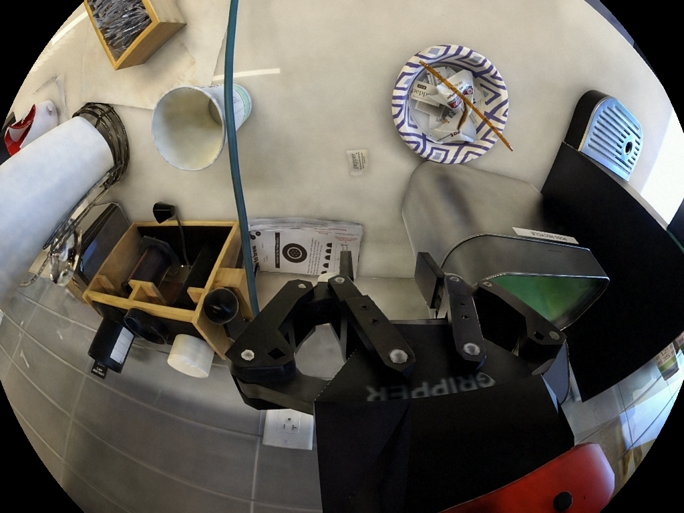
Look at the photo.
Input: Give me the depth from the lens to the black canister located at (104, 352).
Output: Around 234 millimeters.
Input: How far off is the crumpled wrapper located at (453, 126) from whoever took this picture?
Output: Around 260 millimeters.
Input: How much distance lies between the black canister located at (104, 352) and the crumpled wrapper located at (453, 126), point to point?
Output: Around 580 millimeters.
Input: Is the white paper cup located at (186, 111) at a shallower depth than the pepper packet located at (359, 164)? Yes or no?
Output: Yes.
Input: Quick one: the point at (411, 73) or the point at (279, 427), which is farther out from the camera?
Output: The point at (279, 427).
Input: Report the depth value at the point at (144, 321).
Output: Around 253 millimeters.
